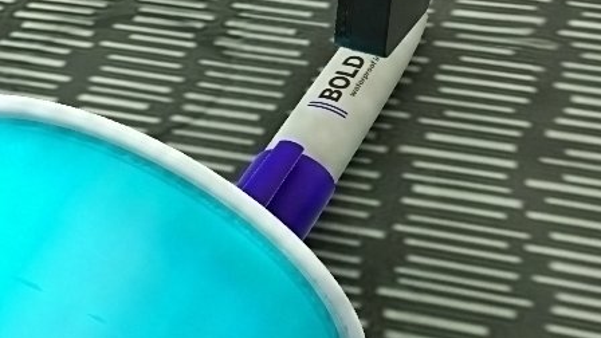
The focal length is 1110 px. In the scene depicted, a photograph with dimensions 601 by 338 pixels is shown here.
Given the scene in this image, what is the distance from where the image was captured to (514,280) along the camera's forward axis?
271mm

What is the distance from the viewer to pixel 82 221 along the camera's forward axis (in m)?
0.168

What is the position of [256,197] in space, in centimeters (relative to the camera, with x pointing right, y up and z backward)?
(-1.0, -0.7, -26.0)

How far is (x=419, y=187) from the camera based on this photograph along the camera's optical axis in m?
0.295

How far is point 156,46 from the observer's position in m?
0.344

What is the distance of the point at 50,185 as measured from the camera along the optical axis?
0.560 feet

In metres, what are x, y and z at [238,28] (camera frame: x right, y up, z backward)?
(-0.020, 0.044, -0.350)

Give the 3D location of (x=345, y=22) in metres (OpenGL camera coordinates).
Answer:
(0.006, 0.020, -0.151)

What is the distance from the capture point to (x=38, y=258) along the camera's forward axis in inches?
6.48

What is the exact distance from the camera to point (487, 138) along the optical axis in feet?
1.012

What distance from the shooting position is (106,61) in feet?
1.113

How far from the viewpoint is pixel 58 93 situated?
12.91 inches
